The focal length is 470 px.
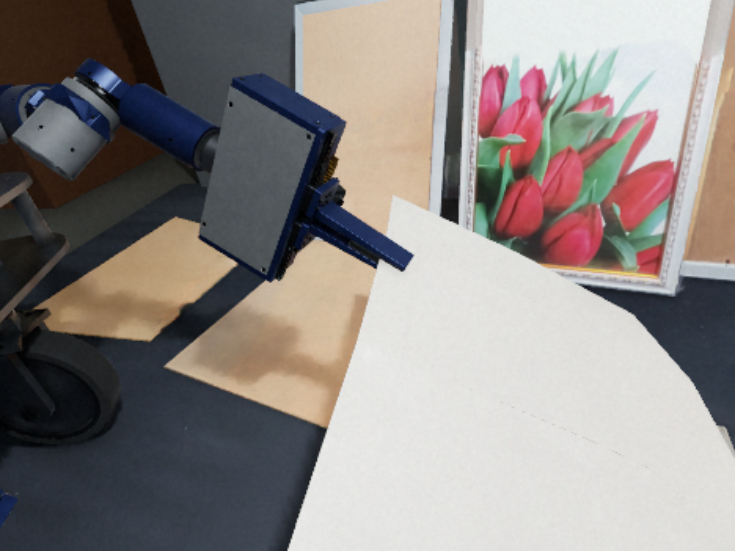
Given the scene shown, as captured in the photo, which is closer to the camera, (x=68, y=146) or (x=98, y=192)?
(x=68, y=146)

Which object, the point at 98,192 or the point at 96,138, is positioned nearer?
the point at 96,138

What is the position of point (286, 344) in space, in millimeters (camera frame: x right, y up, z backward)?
(-135, -116, -765)

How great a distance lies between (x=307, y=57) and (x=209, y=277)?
511mm

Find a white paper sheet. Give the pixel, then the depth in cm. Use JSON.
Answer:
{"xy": [462, 427], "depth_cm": 29.0}

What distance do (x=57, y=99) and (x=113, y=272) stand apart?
80.7 centimetres

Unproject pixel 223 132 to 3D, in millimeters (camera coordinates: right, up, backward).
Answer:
(-116, 114, -377)

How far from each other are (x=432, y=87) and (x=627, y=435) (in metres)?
0.718

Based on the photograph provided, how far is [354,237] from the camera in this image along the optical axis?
1.270 feet

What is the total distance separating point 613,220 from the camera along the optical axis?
2.398 ft

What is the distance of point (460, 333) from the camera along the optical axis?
35.6cm

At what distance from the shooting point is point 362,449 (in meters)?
0.257

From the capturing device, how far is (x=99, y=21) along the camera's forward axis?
175.3cm

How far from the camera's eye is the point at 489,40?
749 millimetres

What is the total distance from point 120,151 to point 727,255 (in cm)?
195.9

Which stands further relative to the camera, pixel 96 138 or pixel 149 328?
pixel 149 328

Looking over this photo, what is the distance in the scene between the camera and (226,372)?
72.8 centimetres

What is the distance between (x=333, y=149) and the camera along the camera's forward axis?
0.389m
